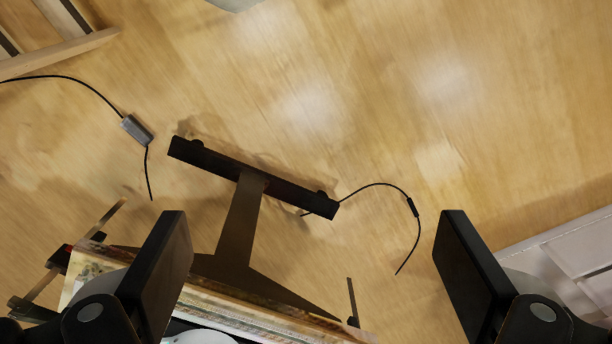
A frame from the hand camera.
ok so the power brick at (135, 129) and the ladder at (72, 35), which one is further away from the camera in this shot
the power brick
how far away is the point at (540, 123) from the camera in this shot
1.27 m
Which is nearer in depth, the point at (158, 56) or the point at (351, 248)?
the point at (158, 56)
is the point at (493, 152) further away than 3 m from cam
nope
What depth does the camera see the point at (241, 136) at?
1.29 m
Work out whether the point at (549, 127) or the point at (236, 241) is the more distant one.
the point at (549, 127)
